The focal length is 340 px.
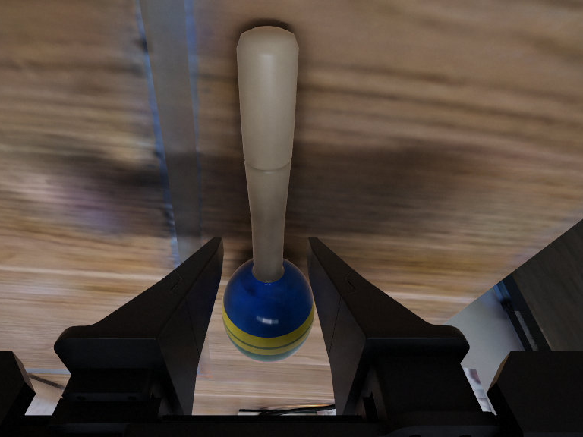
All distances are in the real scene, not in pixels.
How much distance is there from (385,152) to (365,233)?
59 millimetres

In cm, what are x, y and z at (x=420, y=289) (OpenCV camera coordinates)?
(9.3, 5.2, 25.2)

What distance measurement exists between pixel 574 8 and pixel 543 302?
1.862 metres

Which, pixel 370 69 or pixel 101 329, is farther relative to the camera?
pixel 370 69

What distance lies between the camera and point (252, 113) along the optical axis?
11.1 cm

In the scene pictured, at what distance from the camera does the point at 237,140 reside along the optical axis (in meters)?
0.143

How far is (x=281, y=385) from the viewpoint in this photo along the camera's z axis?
45.4 centimetres

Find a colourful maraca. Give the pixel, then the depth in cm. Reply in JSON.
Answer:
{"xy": [269, 306], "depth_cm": 17.2}

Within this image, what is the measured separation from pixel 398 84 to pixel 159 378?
12.9 cm

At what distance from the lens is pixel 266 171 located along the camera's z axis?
126 mm

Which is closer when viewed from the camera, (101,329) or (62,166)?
(101,329)

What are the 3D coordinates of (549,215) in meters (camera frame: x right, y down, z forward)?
(0.139, -0.002, 0.191)

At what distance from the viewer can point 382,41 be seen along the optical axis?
0.377ft

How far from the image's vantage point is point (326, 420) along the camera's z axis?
0.316 ft

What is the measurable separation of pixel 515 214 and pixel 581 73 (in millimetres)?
81

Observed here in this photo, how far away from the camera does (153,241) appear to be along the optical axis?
0.196m

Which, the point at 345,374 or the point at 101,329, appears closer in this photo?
the point at 101,329

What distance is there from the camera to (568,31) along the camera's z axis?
11.6 centimetres
